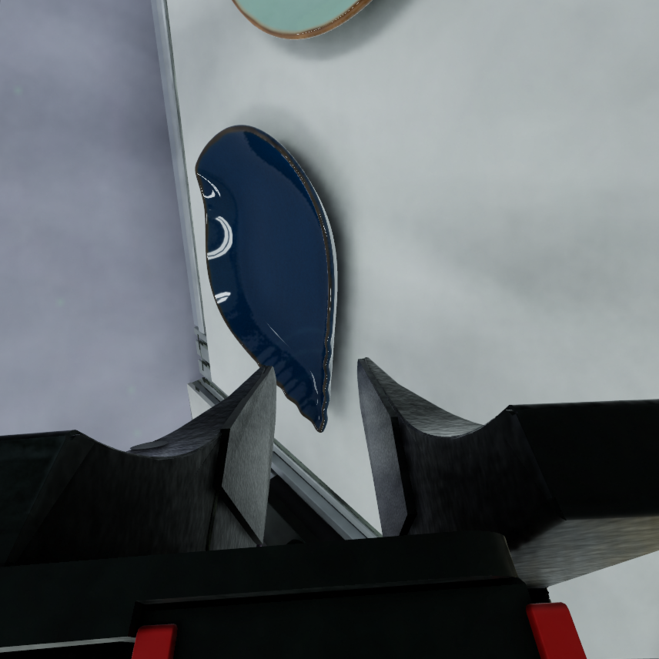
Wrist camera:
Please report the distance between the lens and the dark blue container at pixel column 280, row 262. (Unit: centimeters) 29.0 centimeters.
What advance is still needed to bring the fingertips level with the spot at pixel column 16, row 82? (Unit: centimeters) 28.7 centimeters.
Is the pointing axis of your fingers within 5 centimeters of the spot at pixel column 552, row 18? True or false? False.
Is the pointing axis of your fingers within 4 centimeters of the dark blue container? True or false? False.
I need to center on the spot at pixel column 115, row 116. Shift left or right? Left.
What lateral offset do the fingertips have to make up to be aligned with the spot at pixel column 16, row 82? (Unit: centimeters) 24.2 centimeters to the left.
